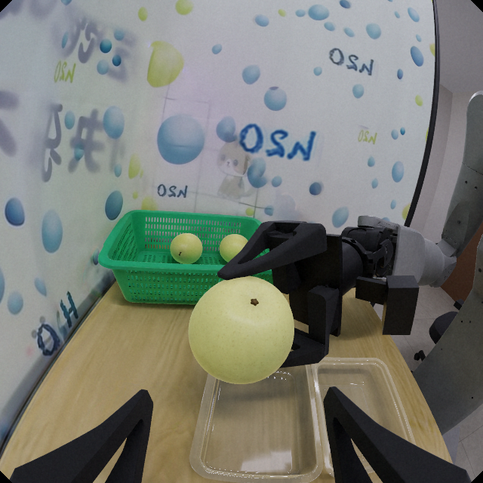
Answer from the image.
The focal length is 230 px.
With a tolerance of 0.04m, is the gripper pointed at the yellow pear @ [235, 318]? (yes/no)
Yes.
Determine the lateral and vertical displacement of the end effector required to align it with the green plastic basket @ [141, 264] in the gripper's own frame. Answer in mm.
left by 148; down by 34
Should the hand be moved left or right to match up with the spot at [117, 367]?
left
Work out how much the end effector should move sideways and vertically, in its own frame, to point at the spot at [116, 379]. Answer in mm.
left by 167; down by 153
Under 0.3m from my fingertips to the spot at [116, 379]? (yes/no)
Yes.
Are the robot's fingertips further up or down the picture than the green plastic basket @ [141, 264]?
Down.
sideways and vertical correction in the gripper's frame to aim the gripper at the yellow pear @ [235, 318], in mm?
left by 1; up by 22
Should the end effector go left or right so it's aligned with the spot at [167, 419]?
left
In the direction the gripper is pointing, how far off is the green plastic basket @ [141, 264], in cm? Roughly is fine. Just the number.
23
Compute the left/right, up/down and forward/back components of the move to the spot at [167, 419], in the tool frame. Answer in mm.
left by 87; down by 170; forward by 68
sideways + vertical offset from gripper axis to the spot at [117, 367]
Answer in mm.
left by 173; down by 150
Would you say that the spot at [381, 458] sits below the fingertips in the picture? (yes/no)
Yes.
